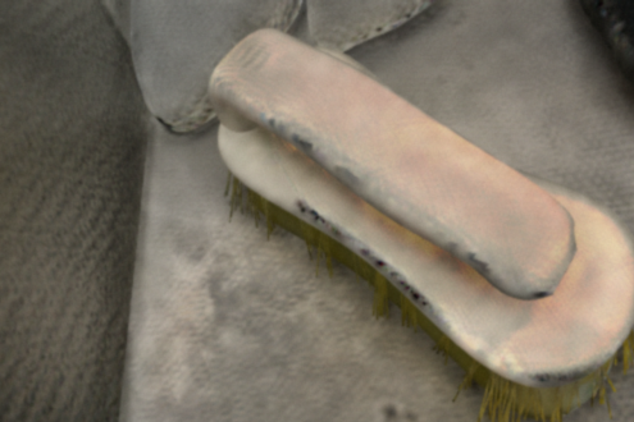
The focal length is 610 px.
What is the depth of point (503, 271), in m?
0.130
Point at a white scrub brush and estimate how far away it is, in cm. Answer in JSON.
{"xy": [550, 258], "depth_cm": 13.1}
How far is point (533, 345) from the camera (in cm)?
15.5
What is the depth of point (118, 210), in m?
0.229
